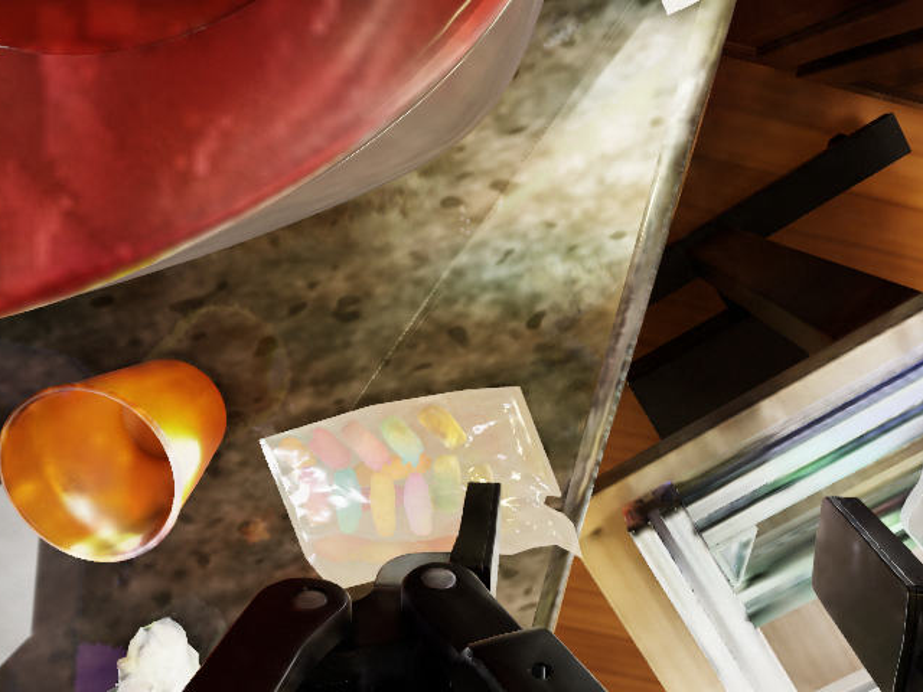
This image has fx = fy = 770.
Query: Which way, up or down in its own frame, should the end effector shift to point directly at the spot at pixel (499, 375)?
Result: down
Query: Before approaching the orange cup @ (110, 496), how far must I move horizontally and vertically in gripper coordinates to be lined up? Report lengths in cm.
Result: left by 23.1 / down by 8.3
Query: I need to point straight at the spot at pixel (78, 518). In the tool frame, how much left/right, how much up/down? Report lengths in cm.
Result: left by 23.4 / down by 8.4
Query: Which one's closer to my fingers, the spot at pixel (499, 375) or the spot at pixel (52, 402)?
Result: spot at pixel (499, 375)
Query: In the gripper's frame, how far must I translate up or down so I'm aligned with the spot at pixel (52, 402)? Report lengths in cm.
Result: down by 2.9
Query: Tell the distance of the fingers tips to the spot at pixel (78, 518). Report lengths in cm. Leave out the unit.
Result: 29.9
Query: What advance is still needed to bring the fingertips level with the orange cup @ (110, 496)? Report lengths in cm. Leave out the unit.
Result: 18.8
